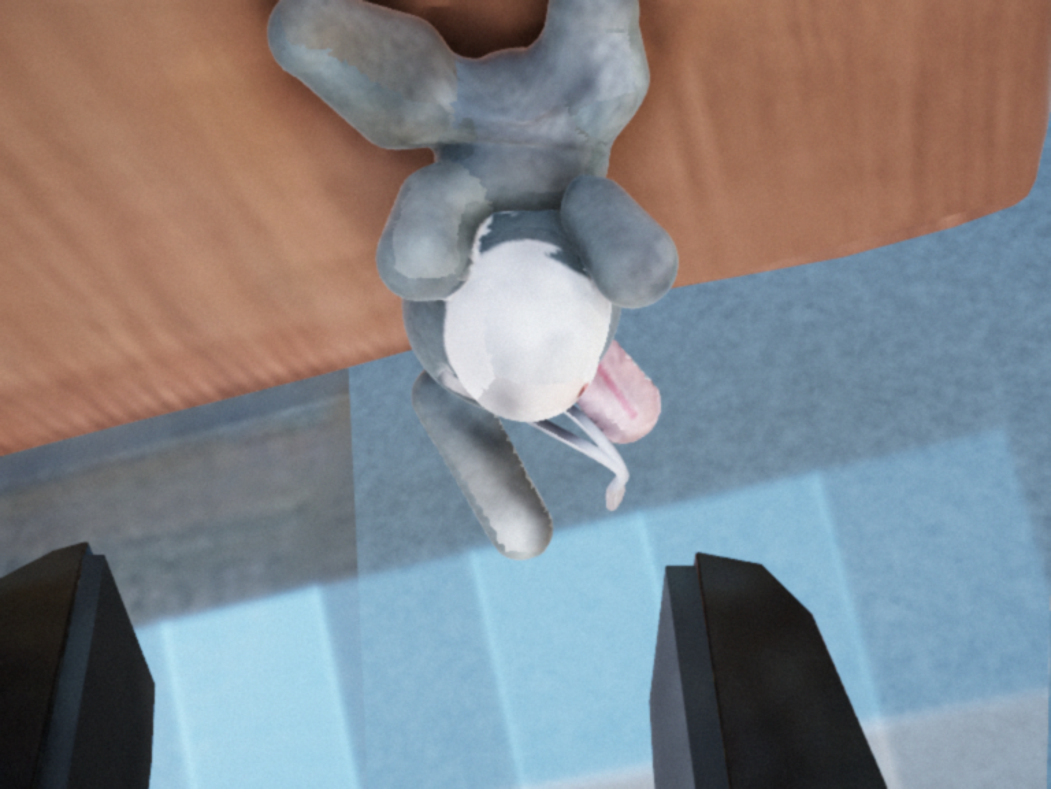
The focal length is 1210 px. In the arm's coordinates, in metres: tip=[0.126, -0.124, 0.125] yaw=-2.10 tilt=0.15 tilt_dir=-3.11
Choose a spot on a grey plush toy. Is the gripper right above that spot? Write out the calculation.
Grey plush toy: pixel (534, 343)
Spot straight below the gripper: (393, 79)
Offset right in the picture ≈ 0.016 m
Offset up in the picture ≈ -0.018 m
Picture right, in the arm's axes = (cos(yaw), sin(yaw)) = (cos(-2.10), sin(-2.10)) = (-0.505, -0.863)
Picture up, in the arm's axes = (-sin(yaw), cos(yaw)) = (0.863, -0.505)
Move = offset right × picture right + offset up × picture up = 0.016 × (-0.505, -0.863) + (-0.018) × (0.863, -0.505) = (-0.024, -0.005) m
Goal = tip + move = (0.126, -0.124) + (-0.024, -0.005) = (0.102, -0.129) m
Length of the move = √((-0.024)² + (-0.005)²) = 0.025 m
Lined up (within 0.02 m)? 0.025 ≥ 0.02, so no
